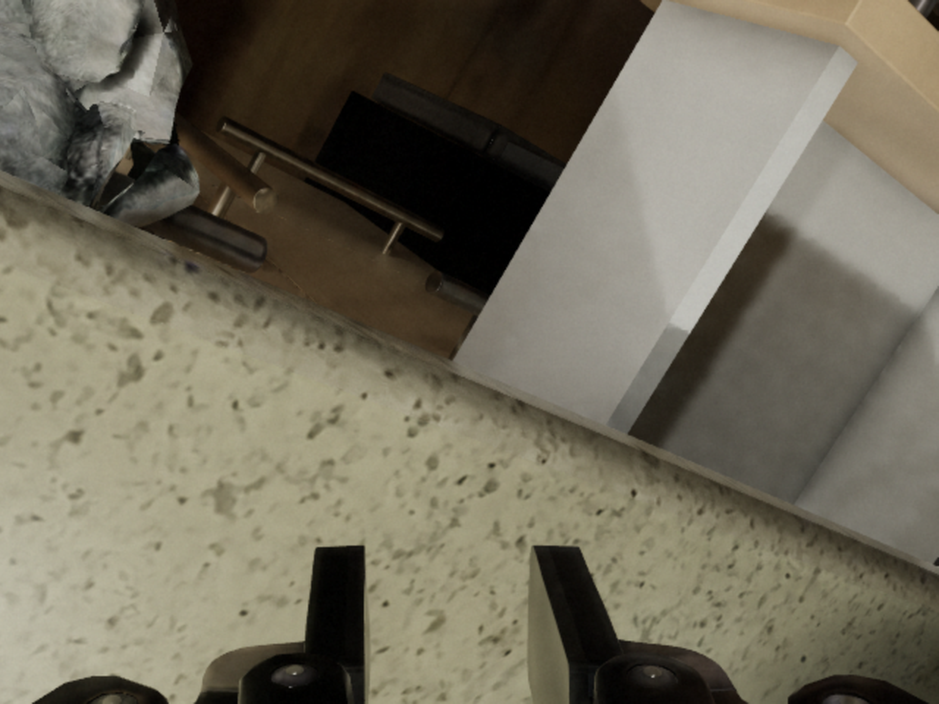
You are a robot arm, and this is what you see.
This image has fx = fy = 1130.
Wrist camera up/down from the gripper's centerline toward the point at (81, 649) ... Down
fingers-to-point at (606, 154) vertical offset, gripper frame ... 5.3 centimeters up
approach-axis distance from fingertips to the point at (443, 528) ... 12.8 centimeters
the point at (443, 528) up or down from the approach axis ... Down
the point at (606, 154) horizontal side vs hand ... Right
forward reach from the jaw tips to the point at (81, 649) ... 8.7 centimeters
